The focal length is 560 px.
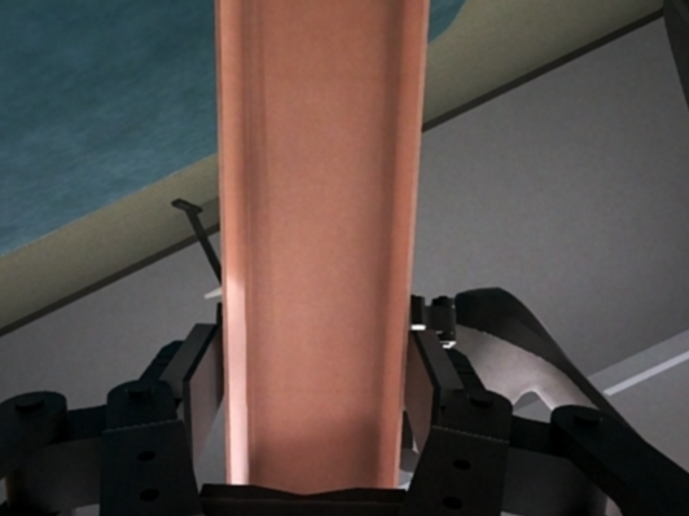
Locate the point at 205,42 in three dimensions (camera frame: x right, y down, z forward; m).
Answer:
(-0.110, -0.170, 0.445)

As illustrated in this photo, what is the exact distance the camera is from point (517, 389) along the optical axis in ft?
1.56

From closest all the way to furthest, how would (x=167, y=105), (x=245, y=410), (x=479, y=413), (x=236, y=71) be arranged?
(x=479, y=413)
(x=236, y=71)
(x=245, y=410)
(x=167, y=105)

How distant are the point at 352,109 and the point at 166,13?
0.966ft

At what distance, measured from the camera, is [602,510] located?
0.10m

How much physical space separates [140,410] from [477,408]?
0.206 feet

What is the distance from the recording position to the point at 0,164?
0.48 metres

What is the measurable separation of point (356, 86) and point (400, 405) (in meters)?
0.08

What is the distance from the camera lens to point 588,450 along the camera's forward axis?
94 millimetres

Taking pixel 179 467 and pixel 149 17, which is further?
pixel 149 17

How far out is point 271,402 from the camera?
16.6 centimetres

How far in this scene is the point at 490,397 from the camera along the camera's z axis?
10.8 centimetres

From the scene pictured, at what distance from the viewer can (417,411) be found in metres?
0.13

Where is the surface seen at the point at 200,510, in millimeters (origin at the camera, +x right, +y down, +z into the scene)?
(-18, 31, 69)

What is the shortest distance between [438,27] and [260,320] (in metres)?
0.61

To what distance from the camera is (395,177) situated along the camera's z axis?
147 millimetres

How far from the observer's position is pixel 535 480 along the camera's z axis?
0.10 m

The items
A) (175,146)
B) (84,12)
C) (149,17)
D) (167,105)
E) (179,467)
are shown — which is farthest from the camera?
(175,146)

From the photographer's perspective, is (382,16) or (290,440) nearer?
(382,16)

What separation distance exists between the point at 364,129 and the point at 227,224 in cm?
4.5

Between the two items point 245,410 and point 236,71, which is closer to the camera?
point 236,71

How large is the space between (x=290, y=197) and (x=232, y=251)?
2.4 centimetres

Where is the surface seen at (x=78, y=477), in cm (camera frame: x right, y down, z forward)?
(-4.9, 4.0, 10.1)
